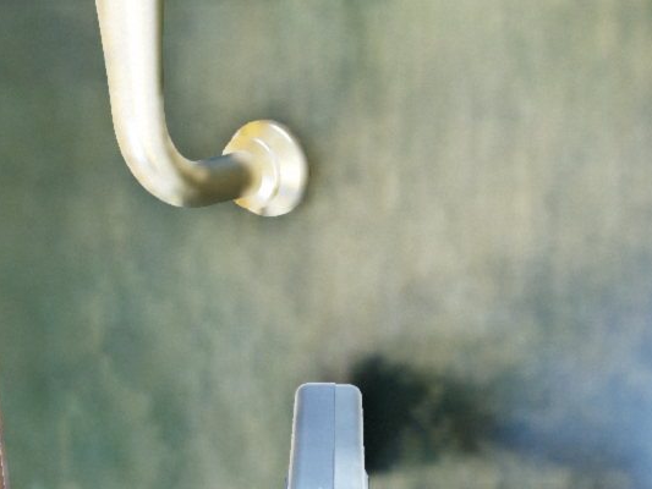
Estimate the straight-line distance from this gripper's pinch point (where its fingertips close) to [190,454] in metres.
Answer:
0.04

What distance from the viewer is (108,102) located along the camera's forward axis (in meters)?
0.18

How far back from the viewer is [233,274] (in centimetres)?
17.0

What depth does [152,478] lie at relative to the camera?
0.20 meters

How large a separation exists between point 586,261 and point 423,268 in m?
0.03

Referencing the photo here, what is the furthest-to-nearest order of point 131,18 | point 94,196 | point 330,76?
point 94,196
point 330,76
point 131,18

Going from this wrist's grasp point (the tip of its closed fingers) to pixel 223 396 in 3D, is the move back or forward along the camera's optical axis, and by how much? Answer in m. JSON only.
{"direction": "forward", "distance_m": 0.019}

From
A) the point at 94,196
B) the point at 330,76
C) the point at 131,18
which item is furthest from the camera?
the point at 94,196

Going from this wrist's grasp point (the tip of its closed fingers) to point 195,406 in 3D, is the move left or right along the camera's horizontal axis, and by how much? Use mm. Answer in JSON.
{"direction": "left", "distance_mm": 26}

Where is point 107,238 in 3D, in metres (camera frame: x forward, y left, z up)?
(0.187, 0.043, 0.001)

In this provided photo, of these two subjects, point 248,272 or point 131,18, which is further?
point 248,272

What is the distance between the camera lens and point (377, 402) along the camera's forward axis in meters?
0.16

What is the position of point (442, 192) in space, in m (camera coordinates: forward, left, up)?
(0.143, -0.018, 0.008)

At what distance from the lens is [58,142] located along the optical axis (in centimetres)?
18.9

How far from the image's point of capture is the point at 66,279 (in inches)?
7.76

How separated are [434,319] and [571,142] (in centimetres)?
3.6

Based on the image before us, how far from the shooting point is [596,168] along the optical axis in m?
0.13

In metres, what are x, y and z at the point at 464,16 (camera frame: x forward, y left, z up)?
(0.134, -0.020, 0.033)

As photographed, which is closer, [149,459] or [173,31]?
[173,31]

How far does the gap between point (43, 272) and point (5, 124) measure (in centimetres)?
3.2

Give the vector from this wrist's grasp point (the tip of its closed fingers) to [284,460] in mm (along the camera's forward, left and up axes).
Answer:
(14, 8, -8)

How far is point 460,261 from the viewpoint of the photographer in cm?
14.3

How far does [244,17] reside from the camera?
157 mm

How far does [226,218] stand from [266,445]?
0.04m

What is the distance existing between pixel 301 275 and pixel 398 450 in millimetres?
34

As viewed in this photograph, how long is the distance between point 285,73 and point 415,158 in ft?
0.09

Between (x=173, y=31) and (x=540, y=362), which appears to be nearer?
(x=540, y=362)
